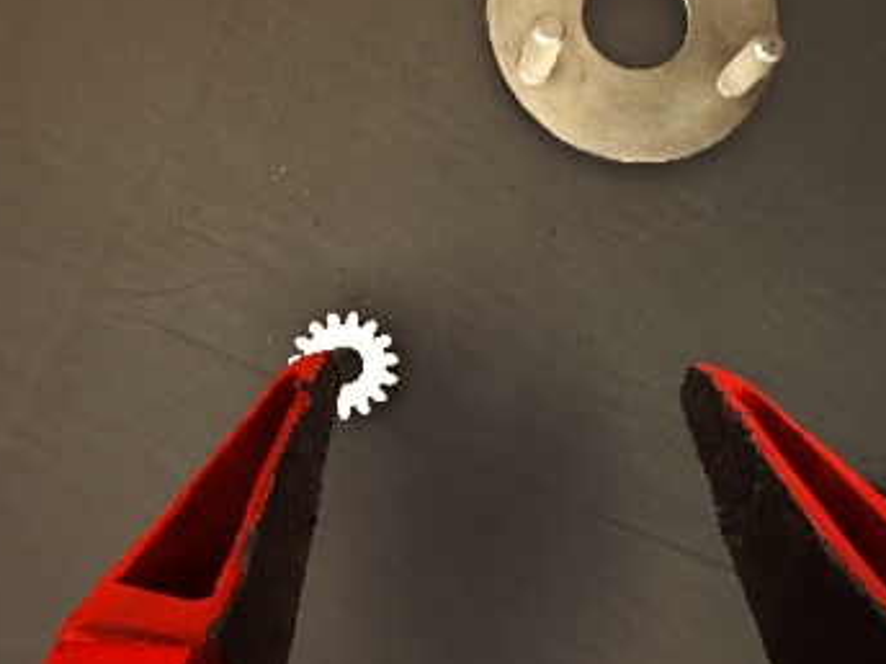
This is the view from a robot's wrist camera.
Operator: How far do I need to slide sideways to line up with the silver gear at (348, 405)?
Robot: Left by 5.6 centimetres
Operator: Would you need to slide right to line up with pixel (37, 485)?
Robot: No
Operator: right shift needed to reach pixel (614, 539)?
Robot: Yes
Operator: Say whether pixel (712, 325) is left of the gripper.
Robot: No
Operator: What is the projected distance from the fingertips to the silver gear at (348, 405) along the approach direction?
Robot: 6.6 centimetres
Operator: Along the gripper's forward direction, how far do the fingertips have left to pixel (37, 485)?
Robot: 5.3 centimetres
